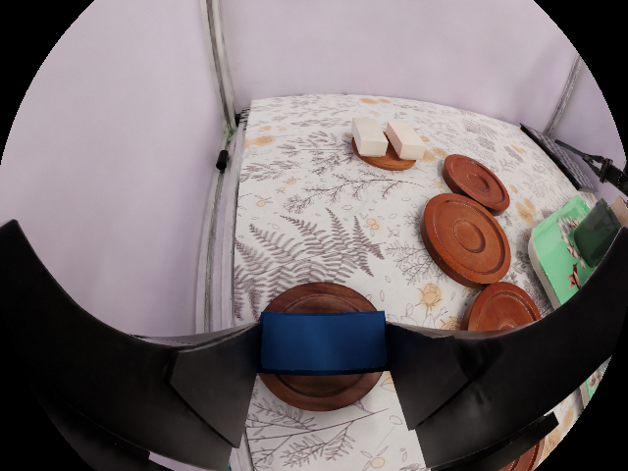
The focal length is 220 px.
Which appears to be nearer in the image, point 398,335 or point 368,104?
point 398,335

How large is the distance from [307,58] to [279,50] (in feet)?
0.190

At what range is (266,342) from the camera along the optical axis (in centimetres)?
9.3

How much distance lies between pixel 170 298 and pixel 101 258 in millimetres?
82

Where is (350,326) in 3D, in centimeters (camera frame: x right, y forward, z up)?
(1.7, 9.8, -4.3)

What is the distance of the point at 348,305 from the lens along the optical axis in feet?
0.482

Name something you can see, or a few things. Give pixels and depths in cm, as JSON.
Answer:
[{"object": "off-white block", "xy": [368, 132], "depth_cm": 23.8}, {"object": "brown coaster", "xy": [466, 249], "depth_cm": 17.3}, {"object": "blue toy brick", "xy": [314, 345], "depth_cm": 9.3}, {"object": "pale pink block", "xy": [407, 143], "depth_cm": 22.9}]

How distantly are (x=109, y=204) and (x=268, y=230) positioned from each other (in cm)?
13.0

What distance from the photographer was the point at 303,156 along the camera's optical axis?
258mm

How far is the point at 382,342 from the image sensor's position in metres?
0.093

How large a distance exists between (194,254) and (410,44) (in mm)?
553

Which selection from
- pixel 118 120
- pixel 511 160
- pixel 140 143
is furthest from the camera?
pixel 511 160

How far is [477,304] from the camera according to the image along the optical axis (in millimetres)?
137

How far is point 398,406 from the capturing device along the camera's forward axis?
0.109 meters

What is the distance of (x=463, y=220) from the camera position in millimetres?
194

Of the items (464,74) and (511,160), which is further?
(464,74)

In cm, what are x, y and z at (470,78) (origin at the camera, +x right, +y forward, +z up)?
(41.0, 37.2, 41.2)

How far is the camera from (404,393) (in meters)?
0.073
